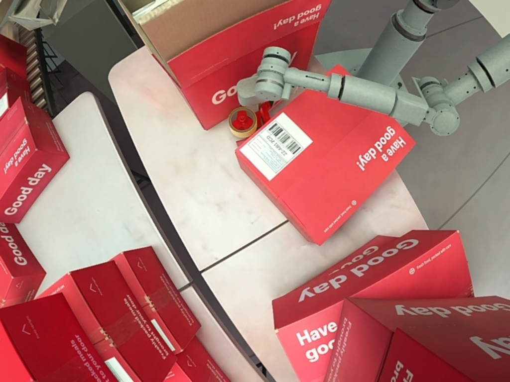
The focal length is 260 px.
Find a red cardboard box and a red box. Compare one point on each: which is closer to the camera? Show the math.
Red cardboard box: at (290, 154), depth: about 64.8 cm
Red box: at (394, 275), depth: about 41.8 cm
Comparison: 41.8 < 64.8
Answer: red box
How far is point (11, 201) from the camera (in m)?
0.715
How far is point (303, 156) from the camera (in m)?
0.646
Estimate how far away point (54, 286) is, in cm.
43.0
